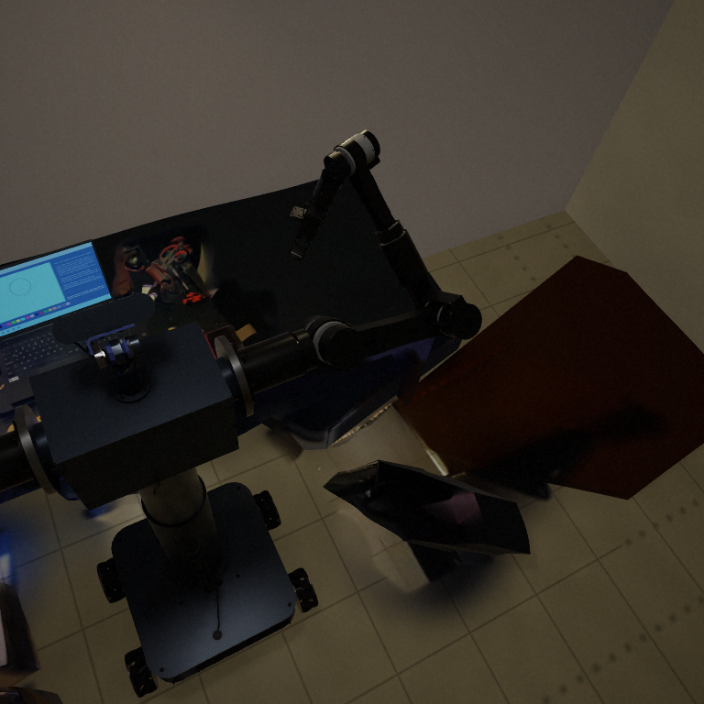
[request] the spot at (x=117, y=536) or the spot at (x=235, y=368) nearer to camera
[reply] The spot at (x=235, y=368).
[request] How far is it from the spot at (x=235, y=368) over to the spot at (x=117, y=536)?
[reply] Approx. 1.2 m.
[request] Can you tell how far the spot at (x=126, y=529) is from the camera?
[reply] Approx. 2.1 m.
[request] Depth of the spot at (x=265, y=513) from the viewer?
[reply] Approx. 2.3 m.
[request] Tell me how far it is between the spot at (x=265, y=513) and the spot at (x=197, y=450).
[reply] Approx. 1.2 m.
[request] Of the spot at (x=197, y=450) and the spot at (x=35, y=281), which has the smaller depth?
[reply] The spot at (x=197, y=450).
